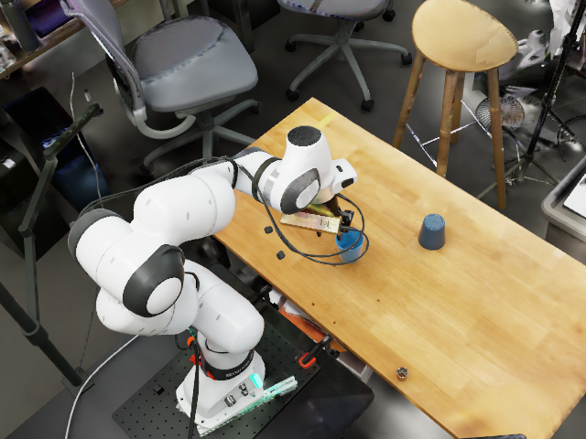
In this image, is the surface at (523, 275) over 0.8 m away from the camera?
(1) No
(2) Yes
2
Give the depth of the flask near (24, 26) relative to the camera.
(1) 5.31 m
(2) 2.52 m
2
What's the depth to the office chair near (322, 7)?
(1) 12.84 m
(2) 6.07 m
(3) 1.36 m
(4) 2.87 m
4
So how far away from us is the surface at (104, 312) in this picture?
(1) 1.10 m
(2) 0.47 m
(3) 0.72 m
1
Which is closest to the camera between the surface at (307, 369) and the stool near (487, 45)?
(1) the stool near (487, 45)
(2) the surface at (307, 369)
2
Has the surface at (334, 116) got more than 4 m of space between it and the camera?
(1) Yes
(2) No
2
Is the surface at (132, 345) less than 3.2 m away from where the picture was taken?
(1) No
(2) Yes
2
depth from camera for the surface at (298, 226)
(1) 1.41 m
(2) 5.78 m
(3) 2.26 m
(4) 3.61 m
1
